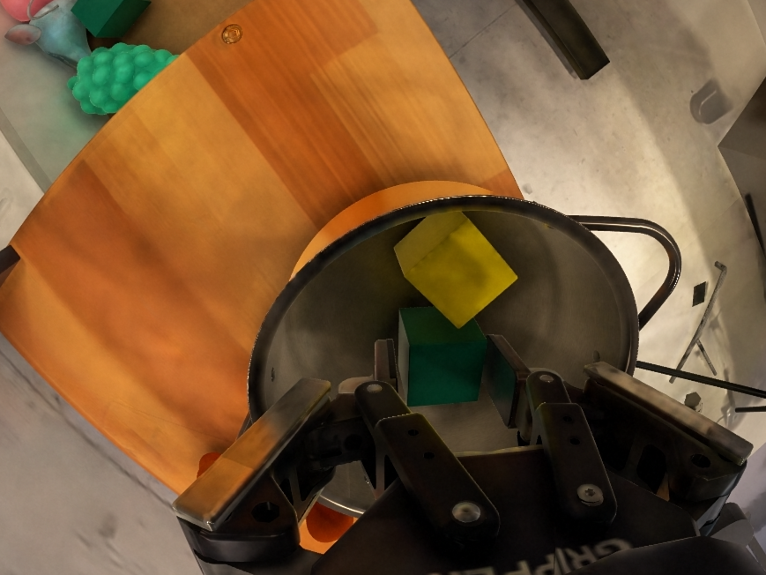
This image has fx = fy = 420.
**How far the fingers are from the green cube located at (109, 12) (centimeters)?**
24.8 cm

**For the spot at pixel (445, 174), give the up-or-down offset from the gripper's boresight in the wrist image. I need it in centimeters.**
Up 7.1 cm

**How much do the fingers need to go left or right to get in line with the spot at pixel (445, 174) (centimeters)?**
Right 0.2 cm

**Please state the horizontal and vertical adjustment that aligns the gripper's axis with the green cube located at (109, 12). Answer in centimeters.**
Left 16.6 cm, up 17.5 cm

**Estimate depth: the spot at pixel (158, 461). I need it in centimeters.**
21.6 cm

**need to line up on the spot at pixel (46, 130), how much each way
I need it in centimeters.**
Left 18.8 cm, up 10.9 cm

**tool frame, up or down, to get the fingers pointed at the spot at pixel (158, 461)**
Down

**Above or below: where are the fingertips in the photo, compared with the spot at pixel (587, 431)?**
Above

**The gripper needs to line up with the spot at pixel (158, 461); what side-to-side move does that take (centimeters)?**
Left 15.0 cm

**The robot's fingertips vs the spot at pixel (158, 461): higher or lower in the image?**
Higher

